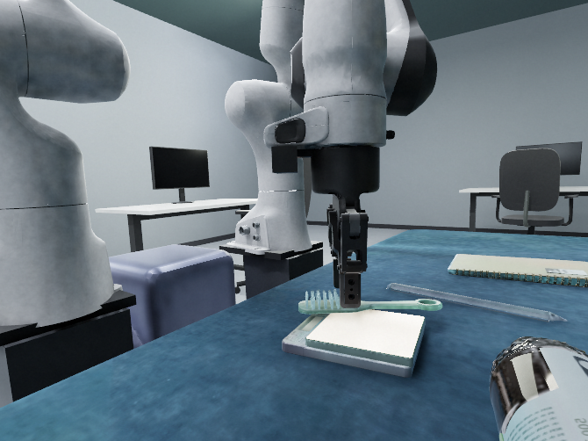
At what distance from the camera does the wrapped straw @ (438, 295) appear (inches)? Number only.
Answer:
18.6
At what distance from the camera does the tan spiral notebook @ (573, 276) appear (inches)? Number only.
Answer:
20.7
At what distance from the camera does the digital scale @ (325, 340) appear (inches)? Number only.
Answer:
13.0
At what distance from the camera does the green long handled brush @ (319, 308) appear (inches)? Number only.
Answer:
15.6
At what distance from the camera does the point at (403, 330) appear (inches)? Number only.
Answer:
13.6
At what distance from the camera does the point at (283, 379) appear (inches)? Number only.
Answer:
11.6
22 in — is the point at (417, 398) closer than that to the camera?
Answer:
yes
